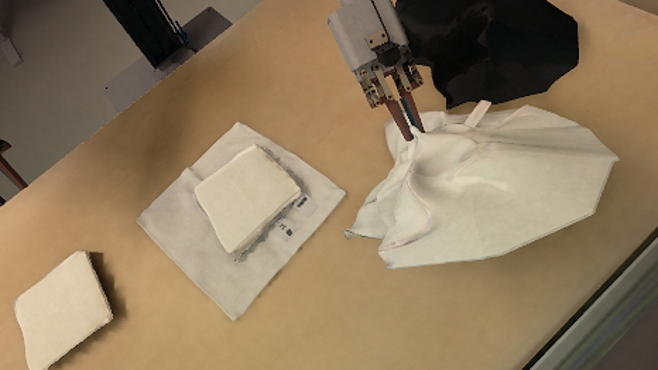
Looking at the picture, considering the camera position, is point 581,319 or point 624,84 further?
point 624,84

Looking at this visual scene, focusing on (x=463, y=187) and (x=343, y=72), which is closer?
(x=463, y=187)

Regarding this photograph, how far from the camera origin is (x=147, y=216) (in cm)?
77.3

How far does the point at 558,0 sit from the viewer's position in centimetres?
85.5

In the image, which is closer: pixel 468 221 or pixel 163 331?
pixel 468 221

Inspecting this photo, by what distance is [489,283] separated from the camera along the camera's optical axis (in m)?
0.64

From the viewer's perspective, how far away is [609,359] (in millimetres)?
472

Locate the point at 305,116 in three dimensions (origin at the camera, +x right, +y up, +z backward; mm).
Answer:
(-51, 142, -827)

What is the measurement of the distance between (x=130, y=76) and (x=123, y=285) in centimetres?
106.5

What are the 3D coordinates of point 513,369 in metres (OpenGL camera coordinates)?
(0.244, -0.247, -0.583)

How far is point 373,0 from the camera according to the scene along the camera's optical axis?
1.793 ft

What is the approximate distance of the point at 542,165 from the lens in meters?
0.46

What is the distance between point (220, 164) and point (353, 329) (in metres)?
0.41

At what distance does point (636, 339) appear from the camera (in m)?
0.45

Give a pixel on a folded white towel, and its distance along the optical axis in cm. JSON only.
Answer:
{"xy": [68, 317], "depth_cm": 66.8}

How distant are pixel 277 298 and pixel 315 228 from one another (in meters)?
0.14

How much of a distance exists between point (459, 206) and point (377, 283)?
0.24 meters

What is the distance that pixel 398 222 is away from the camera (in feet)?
1.68
